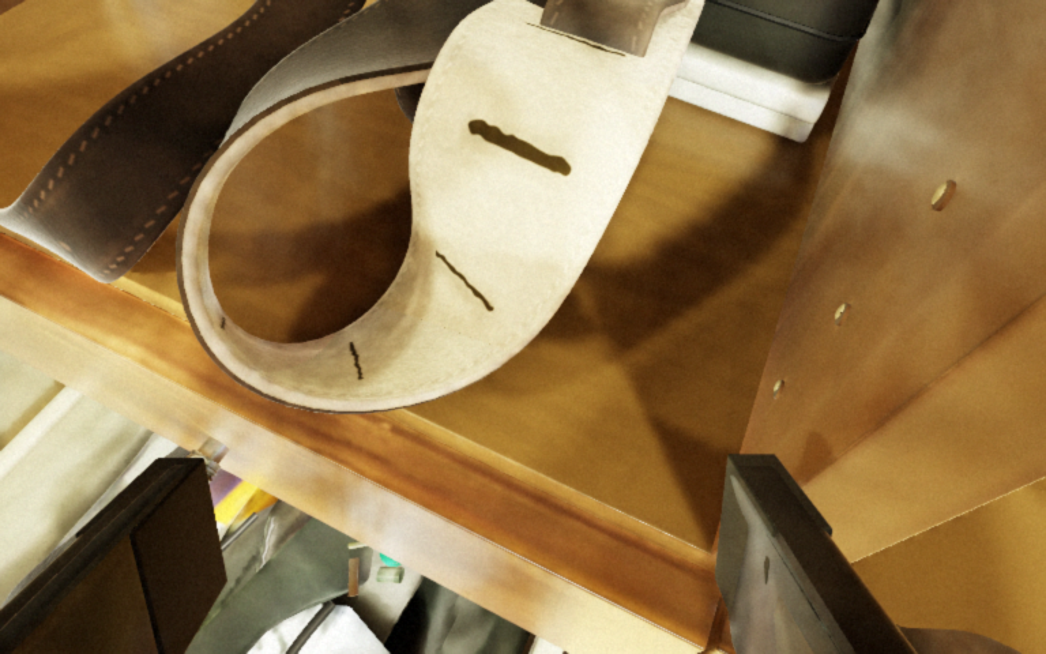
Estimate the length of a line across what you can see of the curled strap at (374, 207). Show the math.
Actual size ≈ 14.5 cm
Opposite edges: (5, 207), (616, 207)
Apparent size = 616 − 5 = 611 px
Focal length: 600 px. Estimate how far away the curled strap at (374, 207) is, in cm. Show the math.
Depth = focal length × actual size ÷ apparent size = 600 × 14.5 ÷ 611 = 14.2 cm
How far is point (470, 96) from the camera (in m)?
0.132
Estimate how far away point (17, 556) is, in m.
0.333
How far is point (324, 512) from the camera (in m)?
0.252
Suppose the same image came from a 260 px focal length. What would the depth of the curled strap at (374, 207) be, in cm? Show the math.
Depth = focal length × actual size ÷ apparent size = 260 × 14.5 ÷ 611 = 6.2 cm
